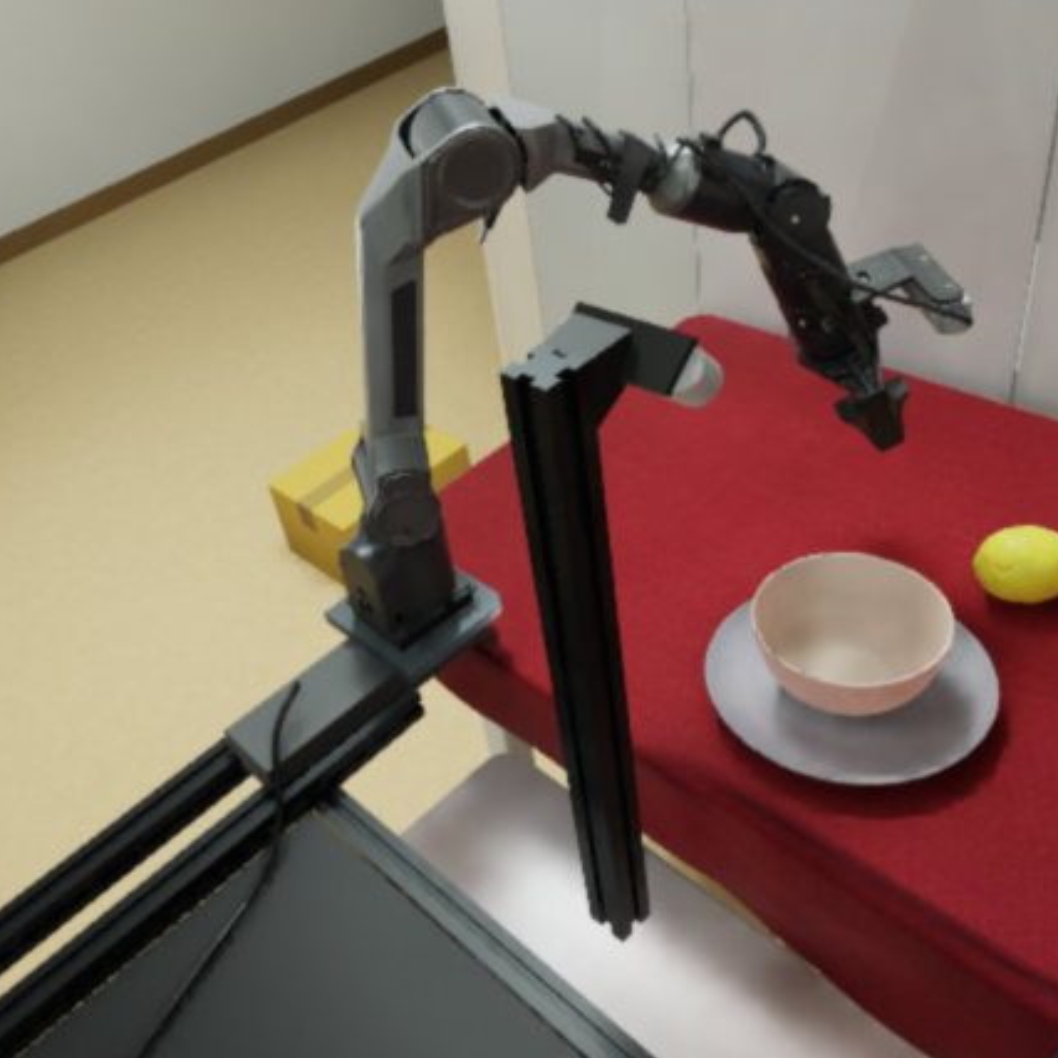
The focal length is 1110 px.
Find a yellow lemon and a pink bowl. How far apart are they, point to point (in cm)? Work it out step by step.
Yellow lemon: pixel (1022, 553), depth ≈ 91.8 cm
Pink bowl: pixel (833, 655), depth ≈ 93.3 cm
Gap across the image ≈ 17.3 cm
Depth gap = 93.3 - 91.8 = 1.5 cm
Distance = √(gap across the image² + depth gap²) = √(17.3² + 1.5²) = 17.4 cm
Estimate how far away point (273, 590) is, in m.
2.35
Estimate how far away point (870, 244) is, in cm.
121.4
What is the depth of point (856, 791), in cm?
84.9
